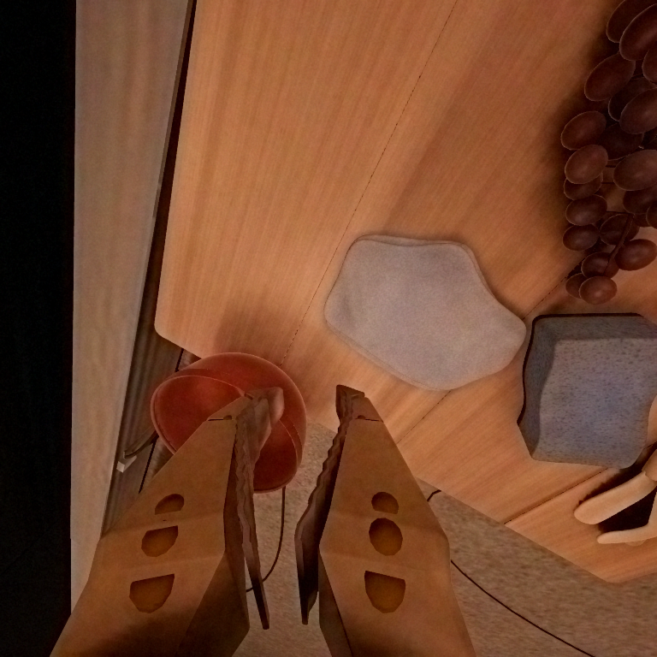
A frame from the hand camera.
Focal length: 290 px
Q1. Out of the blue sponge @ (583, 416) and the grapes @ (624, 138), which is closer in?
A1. The grapes

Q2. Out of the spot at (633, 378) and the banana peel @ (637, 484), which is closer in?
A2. The spot at (633, 378)

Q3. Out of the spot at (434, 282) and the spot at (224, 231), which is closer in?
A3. The spot at (434, 282)

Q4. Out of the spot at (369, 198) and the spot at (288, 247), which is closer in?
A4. The spot at (369, 198)

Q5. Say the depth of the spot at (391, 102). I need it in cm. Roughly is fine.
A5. About 18 cm

